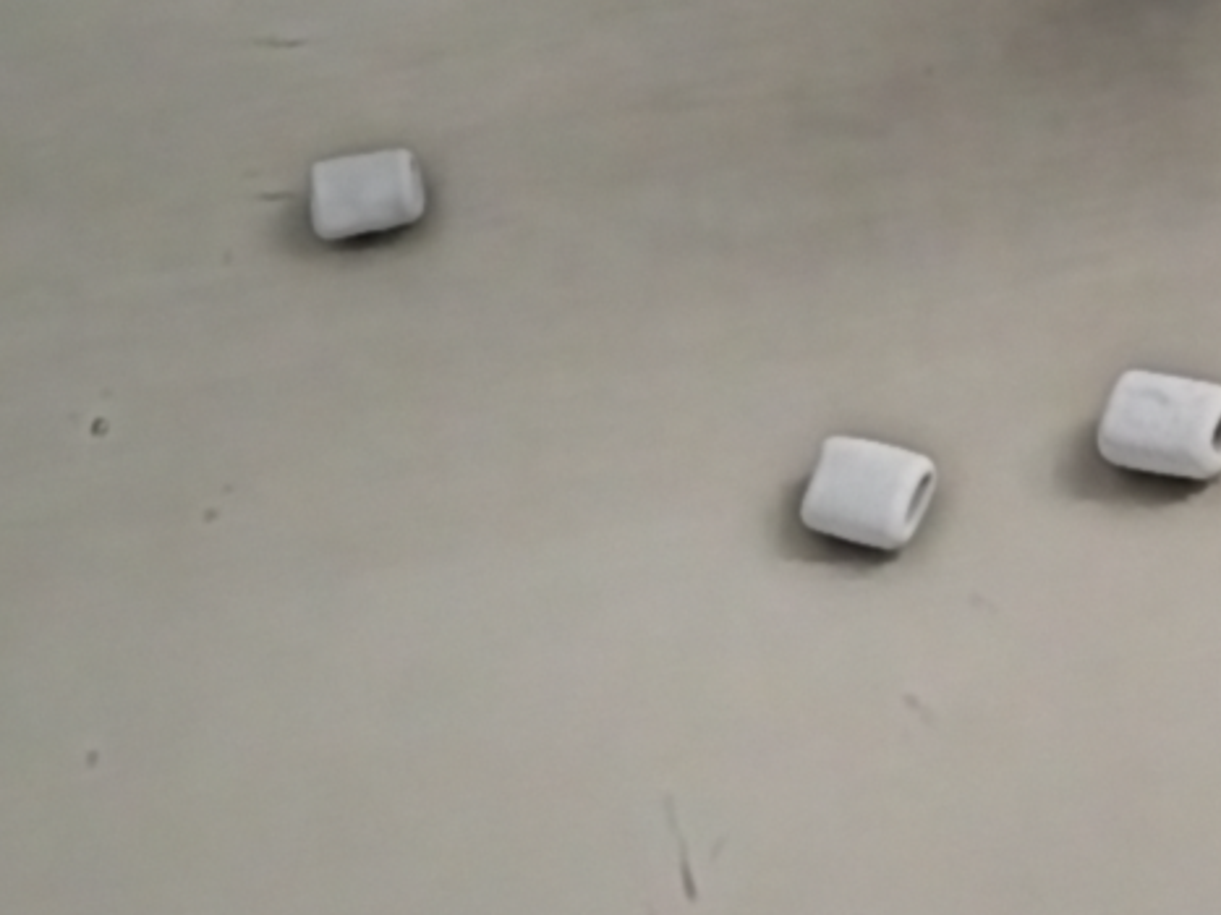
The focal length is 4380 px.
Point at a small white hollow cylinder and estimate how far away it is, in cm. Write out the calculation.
Pixel: (380, 202)
Edges: (311, 202), (423, 183)
Size in pixels = √((423 − 311)² + (202 − 183)²) = 114 px
Actual size ≈ 2.6 cm
Distance = focal length × actual size ÷ size in pixels = 4380 × 2.6 ÷ 114 = 99.9 cm
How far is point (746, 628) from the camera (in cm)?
93.6
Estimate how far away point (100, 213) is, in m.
1.014
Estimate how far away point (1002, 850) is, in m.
0.902
